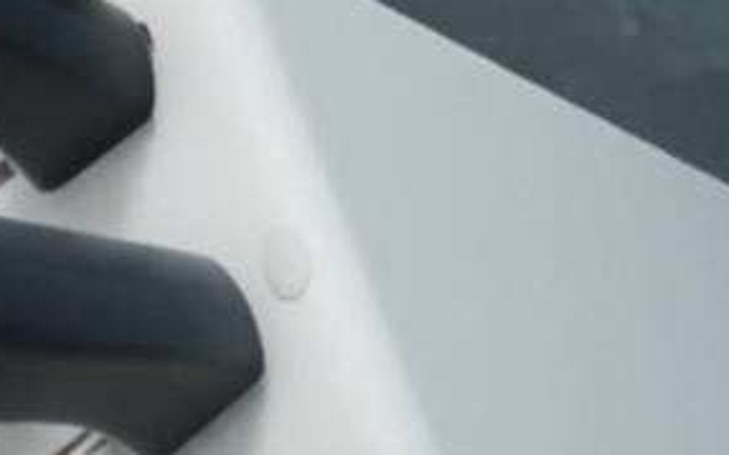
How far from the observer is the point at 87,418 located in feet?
0.739

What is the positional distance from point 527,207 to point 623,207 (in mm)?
21

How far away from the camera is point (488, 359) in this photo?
0.793 feet

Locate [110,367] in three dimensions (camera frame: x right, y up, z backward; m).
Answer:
(-0.018, -0.010, -0.220)

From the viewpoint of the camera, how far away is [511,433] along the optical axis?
237 millimetres

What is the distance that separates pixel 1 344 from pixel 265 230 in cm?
3.3

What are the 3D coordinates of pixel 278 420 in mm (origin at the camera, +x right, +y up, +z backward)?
(-6, -14, -231)

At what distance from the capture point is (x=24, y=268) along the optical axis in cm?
21.4

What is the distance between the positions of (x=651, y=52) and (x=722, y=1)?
0.012m

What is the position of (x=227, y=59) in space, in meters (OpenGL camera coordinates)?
(-0.011, 0.013, -0.245)

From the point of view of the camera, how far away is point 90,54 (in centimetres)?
24.3

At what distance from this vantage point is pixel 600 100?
1.328 ft

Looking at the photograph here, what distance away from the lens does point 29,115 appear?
243 millimetres

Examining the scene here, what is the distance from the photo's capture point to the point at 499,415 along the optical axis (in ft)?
0.777

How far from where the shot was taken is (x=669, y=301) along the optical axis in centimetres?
28.0

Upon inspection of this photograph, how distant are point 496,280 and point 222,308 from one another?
3.1 centimetres
